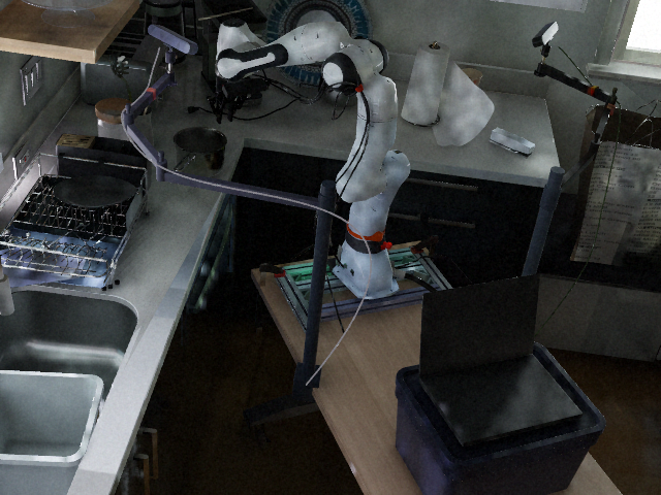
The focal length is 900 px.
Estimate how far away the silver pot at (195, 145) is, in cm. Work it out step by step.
Physical size ≈ 15.6 cm
Opposite edges: (175, 152), (224, 152)
Size in the image = 224 - 175 = 49 px
Distance = focal length * physical size / size in the image = 900 * 15.6 / 49 = 286.5 cm
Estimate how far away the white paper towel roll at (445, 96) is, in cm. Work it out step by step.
Physical size ≈ 32.9 cm
Opposite edges: (412, 72), (485, 126)
Size in the image = sqrt((485 - 412)^2 + (126 - 72)^2) = 91 px
Distance = focal length * physical size / size in the image = 900 * 32.9 / 91 = 325.4 cm
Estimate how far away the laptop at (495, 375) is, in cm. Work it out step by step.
Physical size ≈ 35.2 cm
Opposite edges: (472, 284), (510, 434)
Size in the image = sqrt((510 - 472)^2 + (434 - 284)^2) = 155 px
Distance = focal length * physical size / size in the image = 900 * 35.2 / 155 = 204.4 cm
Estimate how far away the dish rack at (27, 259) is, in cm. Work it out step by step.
Physical size ≈ 33.9 cm
Opposite edges: (11, 219), (135, 223)
Size in the image = sqrt((135 - 11)^2 + (223 - 219)^2) = 124 px
Distance = focal length * physical size / size in the image = 900 * 33.9 / 124 = 246.0 cm
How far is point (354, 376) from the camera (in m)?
2.466
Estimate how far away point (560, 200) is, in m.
3.842
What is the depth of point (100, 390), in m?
2.115
